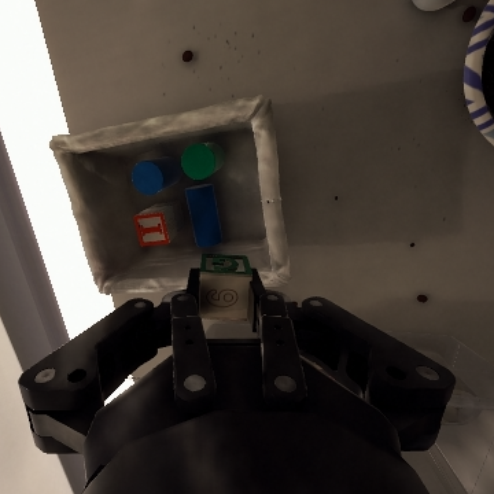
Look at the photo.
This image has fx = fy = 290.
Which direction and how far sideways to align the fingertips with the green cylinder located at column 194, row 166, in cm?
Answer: 2.1 centimetres to the left.
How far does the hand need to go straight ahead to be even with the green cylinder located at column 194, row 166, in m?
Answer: Around 0.082 metres to go.
